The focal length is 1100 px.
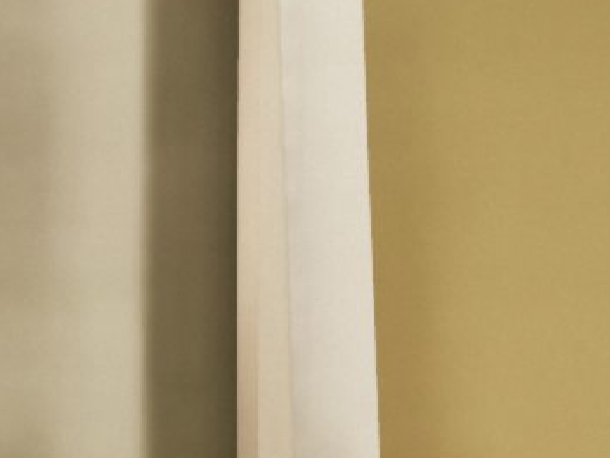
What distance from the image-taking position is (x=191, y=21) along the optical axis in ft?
0.461

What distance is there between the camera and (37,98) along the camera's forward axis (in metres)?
0.140

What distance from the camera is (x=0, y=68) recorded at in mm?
139

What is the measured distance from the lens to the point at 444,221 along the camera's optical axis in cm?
13.9

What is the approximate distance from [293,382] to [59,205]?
0.038 meters

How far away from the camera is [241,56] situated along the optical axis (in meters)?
0.098

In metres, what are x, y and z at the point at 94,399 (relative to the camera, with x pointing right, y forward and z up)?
(-0.027, 0.141, -0.022)

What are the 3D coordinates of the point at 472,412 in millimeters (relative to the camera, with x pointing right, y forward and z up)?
(21, 139, -23)

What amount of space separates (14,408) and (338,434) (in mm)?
42

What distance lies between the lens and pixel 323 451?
0.139 metres

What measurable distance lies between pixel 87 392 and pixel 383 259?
0.137 ft

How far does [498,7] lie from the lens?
5.48 inches

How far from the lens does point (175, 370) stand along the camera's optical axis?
141mm

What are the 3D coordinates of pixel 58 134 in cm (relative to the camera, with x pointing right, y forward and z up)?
(-3.2, 14.0, 1.2)

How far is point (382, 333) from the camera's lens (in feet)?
0.455

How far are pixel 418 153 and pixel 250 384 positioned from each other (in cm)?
5.1
